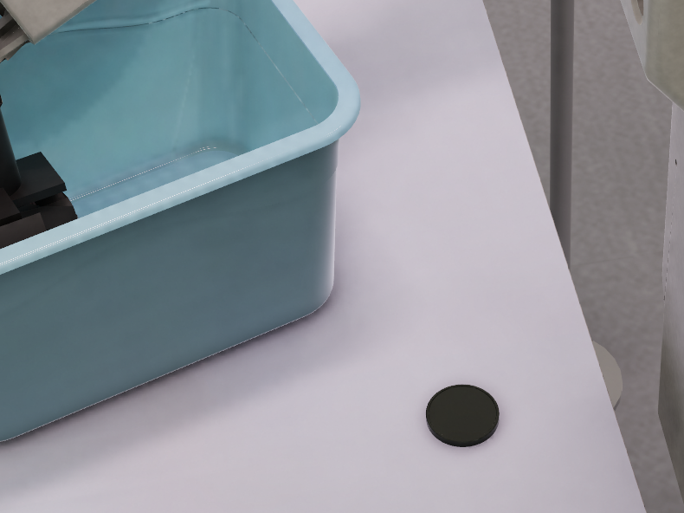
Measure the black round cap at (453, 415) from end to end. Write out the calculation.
True size ≈ 4.7 cm
Edges: (425, 415), (499, 415)
Size in pixels = 499 − 425 = 74 px
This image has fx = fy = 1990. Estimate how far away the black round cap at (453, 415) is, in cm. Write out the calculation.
Distance from the camera = focal length × true size / size in pixels = 1990 × 4.7 / 74 = 126.4 cm
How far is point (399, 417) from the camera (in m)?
1.29
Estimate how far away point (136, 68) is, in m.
1.42
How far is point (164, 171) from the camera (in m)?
1.48
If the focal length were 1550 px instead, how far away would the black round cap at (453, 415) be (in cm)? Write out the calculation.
Distance from the camera = focal length × true size / size in pixels = 1550 × 4.7 / 74 = 98.4 cm
